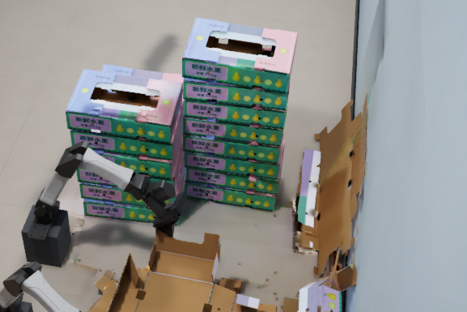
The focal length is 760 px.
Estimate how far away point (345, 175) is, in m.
3.24
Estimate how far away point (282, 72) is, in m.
2.75
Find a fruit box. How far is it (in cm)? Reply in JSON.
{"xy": [94, 113], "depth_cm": 282.2}
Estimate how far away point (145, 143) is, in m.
2.90
